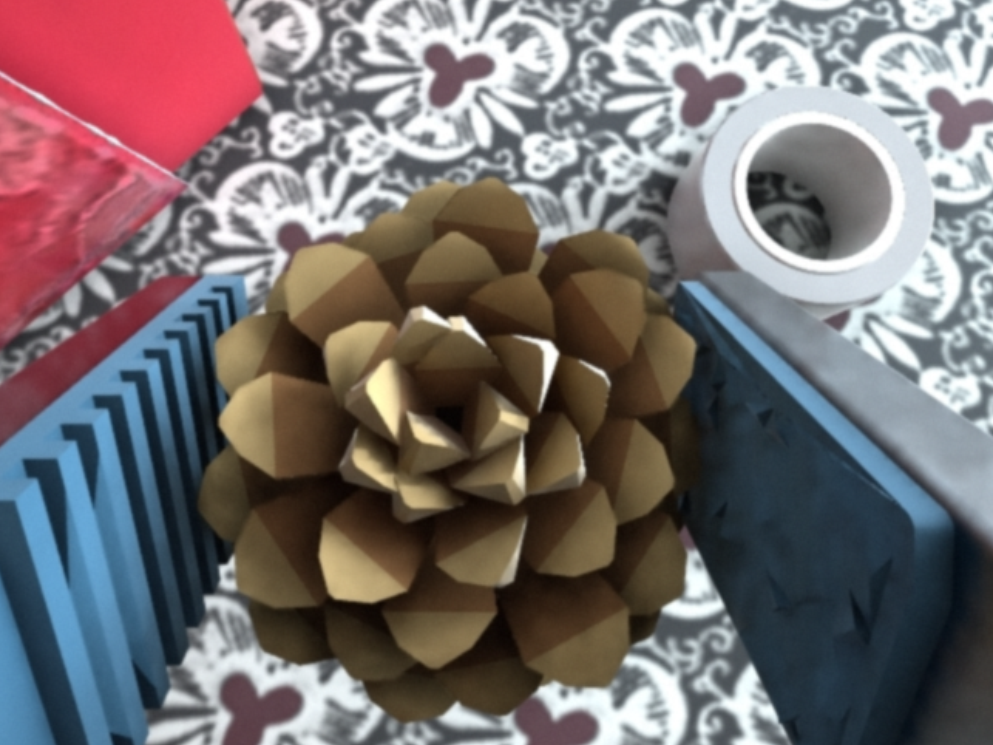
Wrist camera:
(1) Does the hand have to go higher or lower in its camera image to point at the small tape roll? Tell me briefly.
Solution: Up from the camera's view.
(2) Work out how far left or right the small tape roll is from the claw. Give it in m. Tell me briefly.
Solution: Something like 0.053 metres right.
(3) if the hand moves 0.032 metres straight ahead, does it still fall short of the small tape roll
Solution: Yep.
